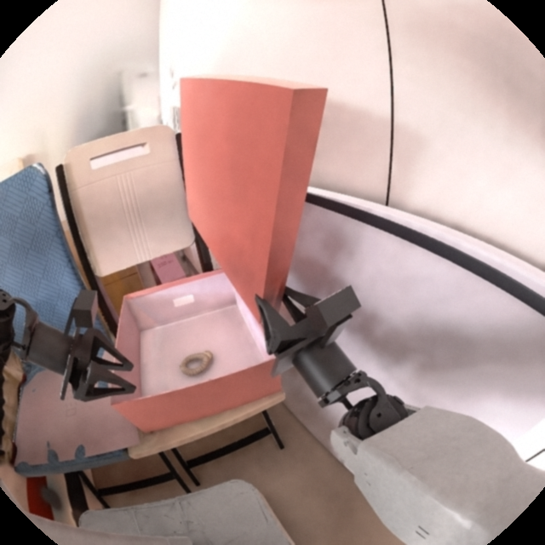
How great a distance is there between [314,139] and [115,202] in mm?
518

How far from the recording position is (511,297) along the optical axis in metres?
0.146

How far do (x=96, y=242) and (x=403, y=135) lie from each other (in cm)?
65.1

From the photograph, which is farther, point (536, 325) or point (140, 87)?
point (140, 87)

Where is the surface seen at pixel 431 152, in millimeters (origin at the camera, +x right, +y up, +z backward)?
(190, 143, -216)

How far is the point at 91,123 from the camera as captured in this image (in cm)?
88.9

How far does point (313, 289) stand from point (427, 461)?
1.098 feet

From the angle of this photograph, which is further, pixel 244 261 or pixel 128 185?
pixel 128 185

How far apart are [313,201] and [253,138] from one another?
0.171 metres

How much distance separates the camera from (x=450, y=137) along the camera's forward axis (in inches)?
7.37

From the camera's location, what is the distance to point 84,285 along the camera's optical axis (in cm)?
49.7

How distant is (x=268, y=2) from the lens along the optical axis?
0.264 m

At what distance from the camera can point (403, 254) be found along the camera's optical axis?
24.7 cm

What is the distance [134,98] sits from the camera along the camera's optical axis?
3.175ft

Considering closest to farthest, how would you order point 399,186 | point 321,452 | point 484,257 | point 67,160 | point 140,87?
point 484,257
point 399,186
point 67,160
point 321,452
point 140,87

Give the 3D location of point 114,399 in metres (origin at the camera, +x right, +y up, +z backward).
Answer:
(-0.258, -0.208, -0.292)

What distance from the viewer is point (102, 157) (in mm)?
416
